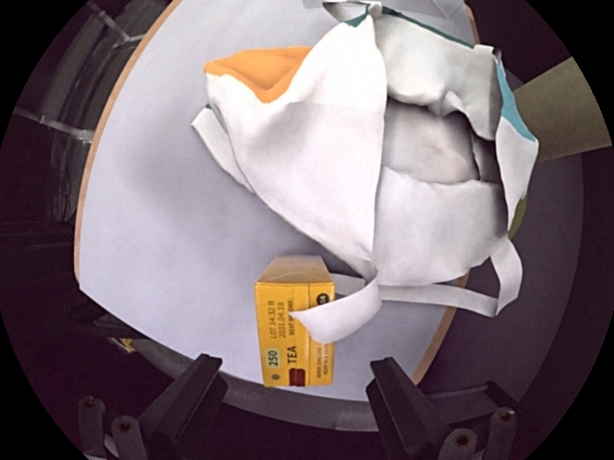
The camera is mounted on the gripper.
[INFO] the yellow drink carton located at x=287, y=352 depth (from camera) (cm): 10
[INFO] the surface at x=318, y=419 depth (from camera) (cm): 90
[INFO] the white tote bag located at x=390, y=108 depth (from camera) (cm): 20
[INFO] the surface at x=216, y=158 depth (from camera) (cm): 20
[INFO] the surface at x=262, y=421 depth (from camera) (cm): 84
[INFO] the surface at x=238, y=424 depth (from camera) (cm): 77
